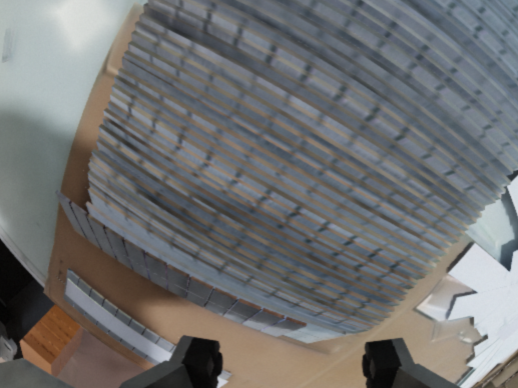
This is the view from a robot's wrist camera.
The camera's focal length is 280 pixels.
what move, relative to the hand itself, reaches the white strip at (x=132, y=335)
=> 4.2 inches left, 1.7 inches down, 1.4 inches forward
pointing line of jaws within 0.6 inches of pixel (x=231, y=274)
Yes or no?
=> no
Determine the axial distance between the fingertips and pixel (x=231, y=274).
=> 0.3 inches
For pixel (x=272, y=307), what's the left/right correction for the gripper?
=> 0.3 inches left
Looking down the gripper's axis, how far ahead of the tips is pixel (x=272, y=307)?
=> 0.5 inches
